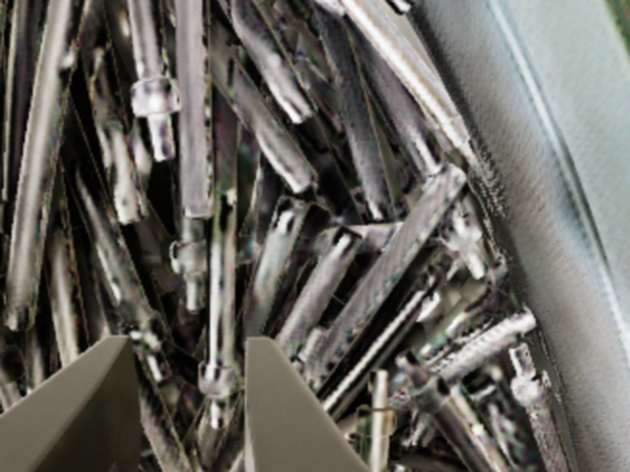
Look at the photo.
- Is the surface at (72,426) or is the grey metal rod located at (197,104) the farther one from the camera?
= grey metal rod located at (197,104)
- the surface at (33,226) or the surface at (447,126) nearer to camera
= surface at (33,226)
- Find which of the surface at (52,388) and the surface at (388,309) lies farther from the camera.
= surface at (388,309)
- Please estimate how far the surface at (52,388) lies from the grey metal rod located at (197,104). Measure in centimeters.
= 7.5
